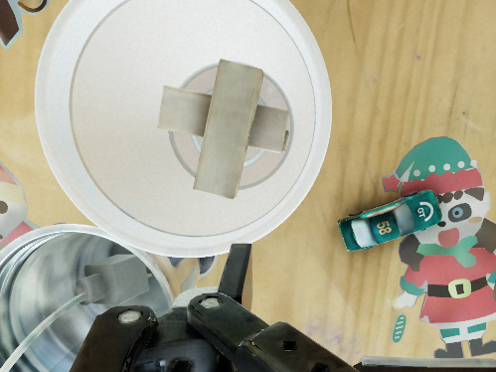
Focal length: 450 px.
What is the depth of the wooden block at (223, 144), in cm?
25.2
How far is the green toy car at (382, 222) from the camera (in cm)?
30.4
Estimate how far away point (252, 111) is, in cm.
25.6
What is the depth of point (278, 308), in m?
0.335
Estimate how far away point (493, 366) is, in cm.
9.6
